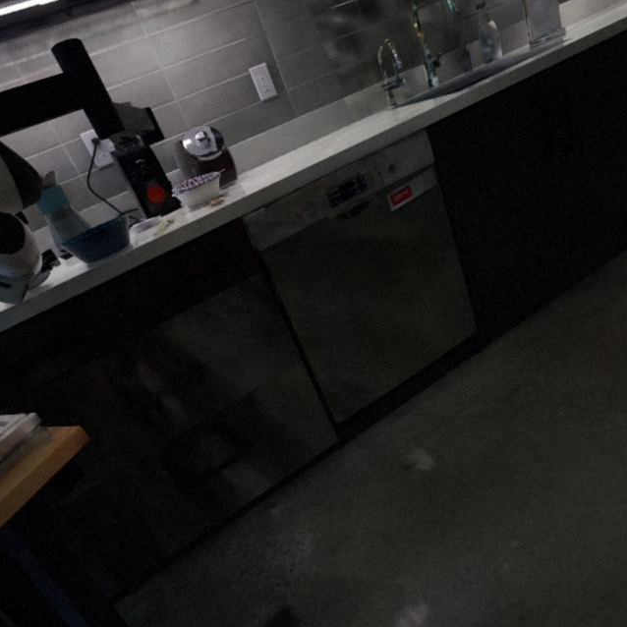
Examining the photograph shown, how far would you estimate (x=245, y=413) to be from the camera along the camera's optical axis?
1.322 metres

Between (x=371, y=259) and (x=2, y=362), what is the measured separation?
958 mm

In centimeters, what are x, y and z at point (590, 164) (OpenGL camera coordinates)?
(100.8, 54.2, -169.7)

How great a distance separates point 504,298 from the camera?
1665 millimetres

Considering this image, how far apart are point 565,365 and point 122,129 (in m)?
1.494

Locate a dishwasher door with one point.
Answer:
[387, 221]

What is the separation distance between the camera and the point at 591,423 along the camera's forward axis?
1.259 m

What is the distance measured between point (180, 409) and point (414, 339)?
748 mm

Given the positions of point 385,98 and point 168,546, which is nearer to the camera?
point 168,546

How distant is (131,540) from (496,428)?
107.1cm

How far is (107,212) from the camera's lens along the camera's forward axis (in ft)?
5.172

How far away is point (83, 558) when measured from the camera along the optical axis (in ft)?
3.988

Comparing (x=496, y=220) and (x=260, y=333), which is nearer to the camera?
(x=260, y=333)

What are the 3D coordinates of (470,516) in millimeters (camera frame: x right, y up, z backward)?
(387, -501, -1149)

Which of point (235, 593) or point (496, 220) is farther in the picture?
point (496, 220)

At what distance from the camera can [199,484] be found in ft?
4.169

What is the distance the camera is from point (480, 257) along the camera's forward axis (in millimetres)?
1570

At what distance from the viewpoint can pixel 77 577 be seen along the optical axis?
0.844m
